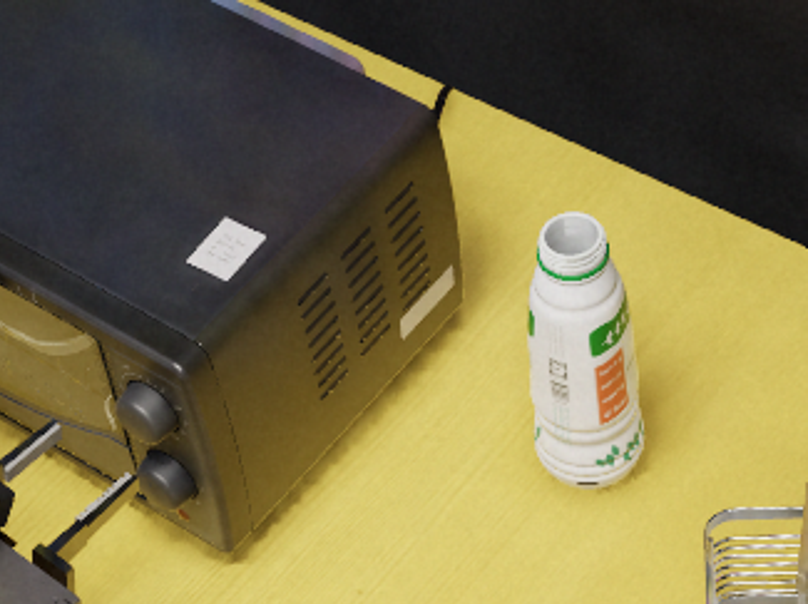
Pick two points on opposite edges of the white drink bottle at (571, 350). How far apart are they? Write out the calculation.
Real size ≈ 5.9 cm
Edges: (529, 355), (633, 345)
Apparent size = √((633 − 529)² + (355 − 345)²) = 104 px
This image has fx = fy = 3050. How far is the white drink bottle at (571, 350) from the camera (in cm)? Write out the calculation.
Depth = focal length × real size ÷ apparent size = 3050 × 5.9 ÷ 104 = 173.0 cm
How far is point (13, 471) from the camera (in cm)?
169.8
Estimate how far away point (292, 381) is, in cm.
175.8
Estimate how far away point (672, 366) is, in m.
1.86
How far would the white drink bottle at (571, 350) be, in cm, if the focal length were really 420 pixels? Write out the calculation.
Depth = focal length × real size ÷ apparent size = 420 × 5.9 ÷ 104 = 23.8 cm
